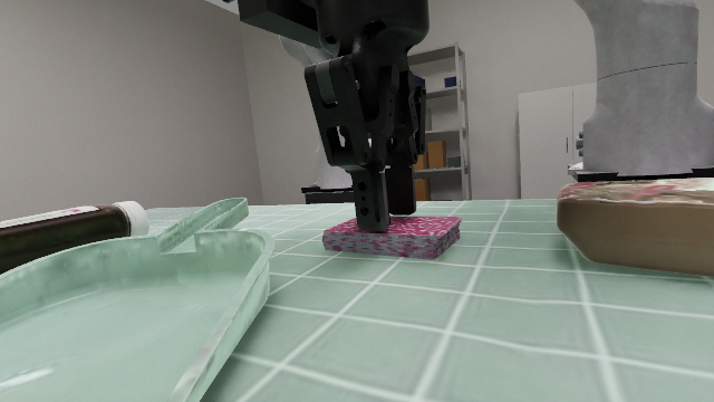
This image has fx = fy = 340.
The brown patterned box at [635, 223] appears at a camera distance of 15.8 centimeters.
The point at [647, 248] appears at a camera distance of 15.6 centimeters.
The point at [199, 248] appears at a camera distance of 19.8 centimeters.
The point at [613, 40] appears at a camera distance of 47.2 centimeters.
